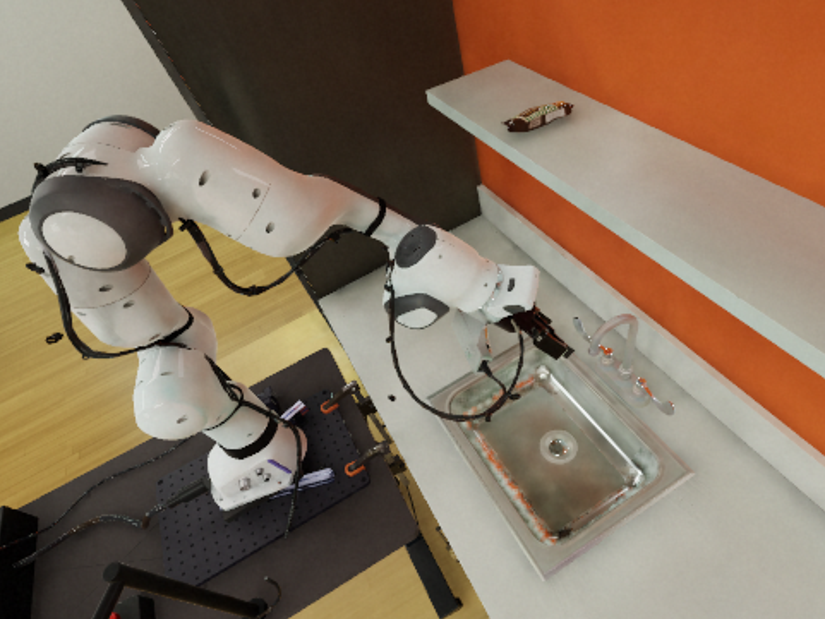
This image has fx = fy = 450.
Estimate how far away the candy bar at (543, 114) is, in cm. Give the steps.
True size ≈ 11.8 cm
Edge pixels: (507, 128), (570, 104)
Size in pixels = √((570 − 507)² + (128 − 104)²) = 67 px
Distance from the camera = focal length × true size / size in pixels = 450 × 11.8 / 67 = 79.3 cm
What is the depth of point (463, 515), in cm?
92.1
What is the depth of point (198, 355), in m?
0.738
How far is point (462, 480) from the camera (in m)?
0.964
